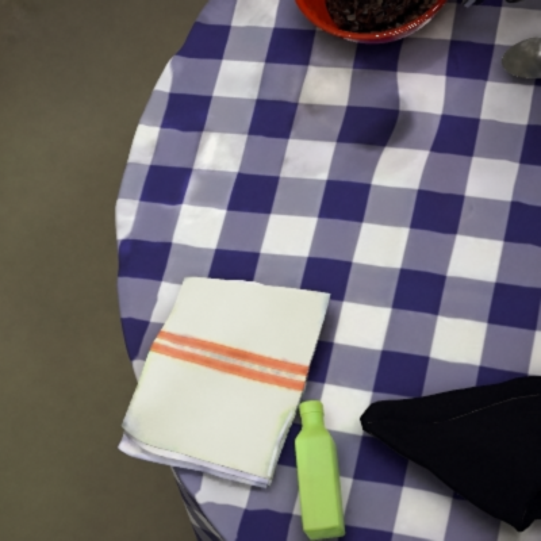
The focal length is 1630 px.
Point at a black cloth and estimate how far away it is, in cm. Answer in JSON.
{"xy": [488, 419], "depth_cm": 134.8}
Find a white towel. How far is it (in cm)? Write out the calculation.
Pixel: (206, 396)
Opposite edges: (196, 470), (247, 281)
Apparent size = sqrt((247 - 196)^2 + (470 - 281)^2) = 196 px
Actual size: about 18.1 cm
Distance from the camera = focal length * actual size / apparent size = 1630 * 18.1 / 196 = 150.5 cm
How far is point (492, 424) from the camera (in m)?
1.344
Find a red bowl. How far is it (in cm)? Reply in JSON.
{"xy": [314, 10], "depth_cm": 159.0}
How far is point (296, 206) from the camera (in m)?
1.544
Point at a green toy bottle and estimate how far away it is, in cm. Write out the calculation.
Pixel: (315, 517)
Opposite edges: (297, 471), (338, 467)
Apparent size = sqrt((338 - 297)^2 + (471 - 467)^2) = 41 px
Actual size: about 3.5 cm
Distance from the camera = focal length * actual size / apparent size = 1630 * 3.5 / 41 = 139.1 cm
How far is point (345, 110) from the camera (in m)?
1.571
